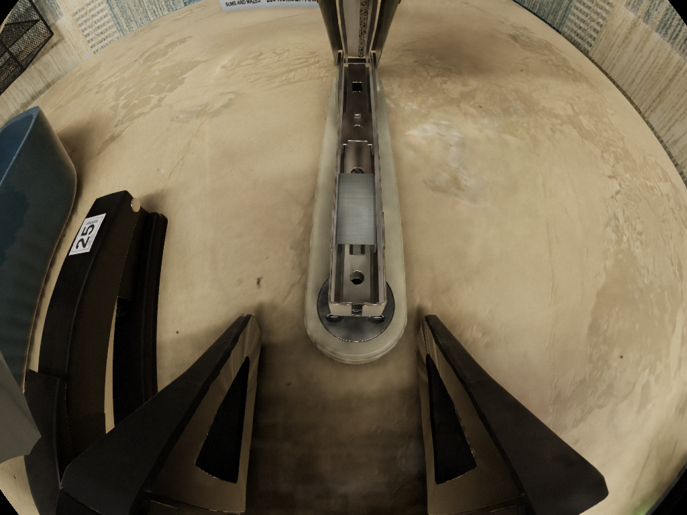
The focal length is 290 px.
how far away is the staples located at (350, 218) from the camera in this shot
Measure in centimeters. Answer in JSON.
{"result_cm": 9.0}
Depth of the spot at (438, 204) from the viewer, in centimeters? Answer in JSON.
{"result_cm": 12.3}
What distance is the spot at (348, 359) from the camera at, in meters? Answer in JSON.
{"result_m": 0.094}
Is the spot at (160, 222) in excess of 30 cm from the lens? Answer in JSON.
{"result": false}
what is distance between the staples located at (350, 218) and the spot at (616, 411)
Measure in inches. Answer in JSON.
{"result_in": 6.5}
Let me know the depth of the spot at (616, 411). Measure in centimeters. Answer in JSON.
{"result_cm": 8.3}
